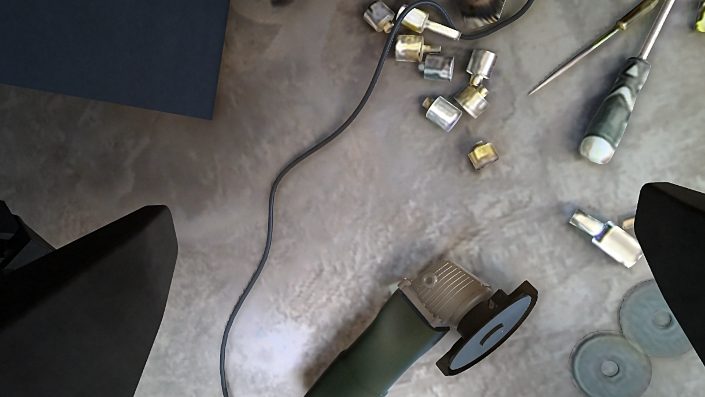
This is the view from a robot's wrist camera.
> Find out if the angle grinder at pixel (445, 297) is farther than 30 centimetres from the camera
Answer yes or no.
yes
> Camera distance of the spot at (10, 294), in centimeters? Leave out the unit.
7.3
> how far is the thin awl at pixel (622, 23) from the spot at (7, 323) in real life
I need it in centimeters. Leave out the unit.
61.9
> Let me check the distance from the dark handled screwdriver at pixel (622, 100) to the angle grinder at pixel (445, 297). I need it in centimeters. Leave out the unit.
25.4
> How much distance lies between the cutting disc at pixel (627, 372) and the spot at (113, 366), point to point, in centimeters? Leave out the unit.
62.1
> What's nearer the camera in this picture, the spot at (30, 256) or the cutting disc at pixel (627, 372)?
spot at (30, 256)
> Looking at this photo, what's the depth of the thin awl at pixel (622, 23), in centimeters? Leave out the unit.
57.3
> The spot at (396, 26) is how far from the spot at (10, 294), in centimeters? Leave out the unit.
56.3
